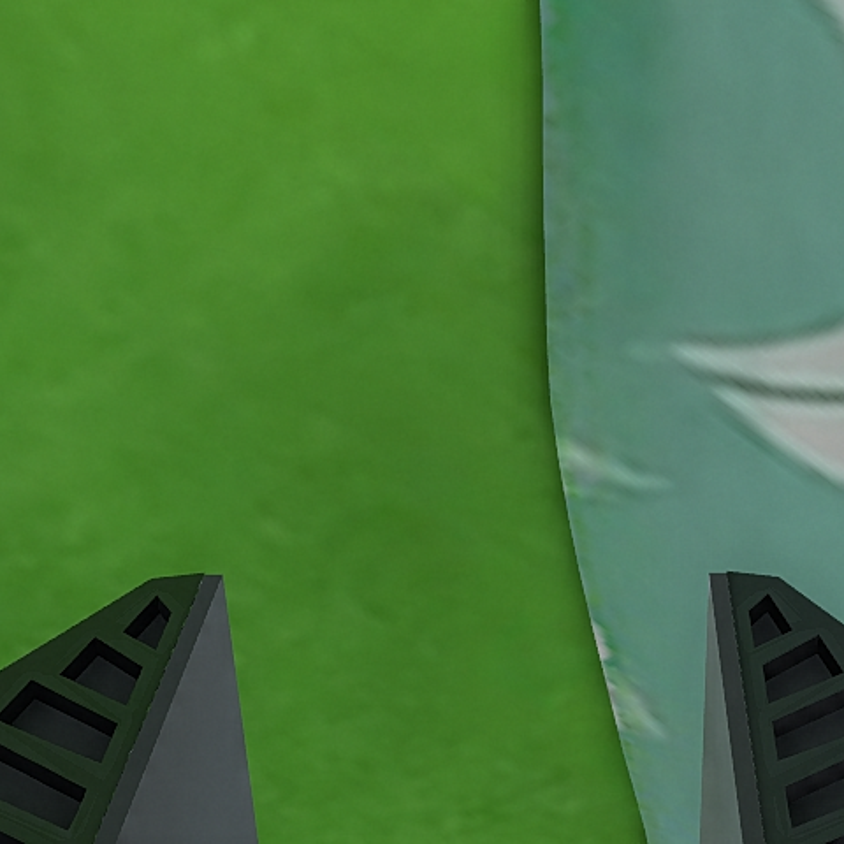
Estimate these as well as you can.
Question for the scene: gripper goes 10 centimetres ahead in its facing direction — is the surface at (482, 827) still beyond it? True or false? False.
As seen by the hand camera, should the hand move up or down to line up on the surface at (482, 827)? Down.
